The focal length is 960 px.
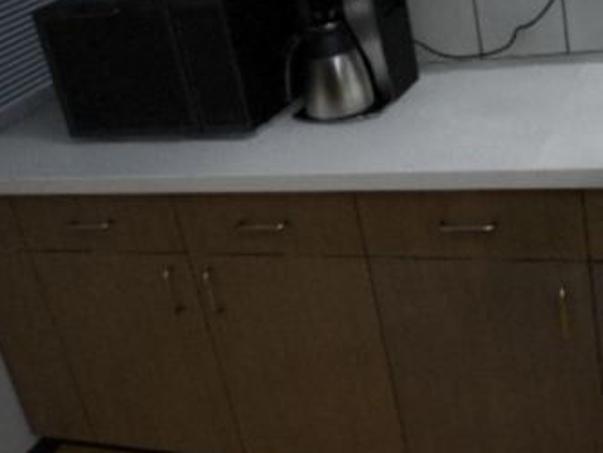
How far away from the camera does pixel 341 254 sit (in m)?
1.94

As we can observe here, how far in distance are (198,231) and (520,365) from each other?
0.72 metres

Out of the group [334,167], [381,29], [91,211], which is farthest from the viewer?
[91,211]

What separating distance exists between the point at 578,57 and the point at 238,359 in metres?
1.02

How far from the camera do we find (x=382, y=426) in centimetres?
211.0

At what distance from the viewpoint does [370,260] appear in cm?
191.2

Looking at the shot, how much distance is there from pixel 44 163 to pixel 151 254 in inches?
13.18

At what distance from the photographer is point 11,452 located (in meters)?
2.58

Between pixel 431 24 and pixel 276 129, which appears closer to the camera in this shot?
pixel 276 129

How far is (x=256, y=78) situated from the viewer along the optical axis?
2.06 m

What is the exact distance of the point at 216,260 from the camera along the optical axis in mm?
2078

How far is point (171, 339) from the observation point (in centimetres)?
225.1

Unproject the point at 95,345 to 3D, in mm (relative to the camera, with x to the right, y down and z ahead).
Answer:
(-497, 285, 2367)

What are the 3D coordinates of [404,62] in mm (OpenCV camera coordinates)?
(230, -366, 2126)

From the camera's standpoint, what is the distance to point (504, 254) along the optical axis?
1.78 meters

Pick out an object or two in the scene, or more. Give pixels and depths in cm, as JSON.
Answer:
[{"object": "microwave door", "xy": [124, 53], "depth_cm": 210.2}, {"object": "cabinet door", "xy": [147, 343], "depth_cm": 228.9}]

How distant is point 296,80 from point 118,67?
0.40 meters
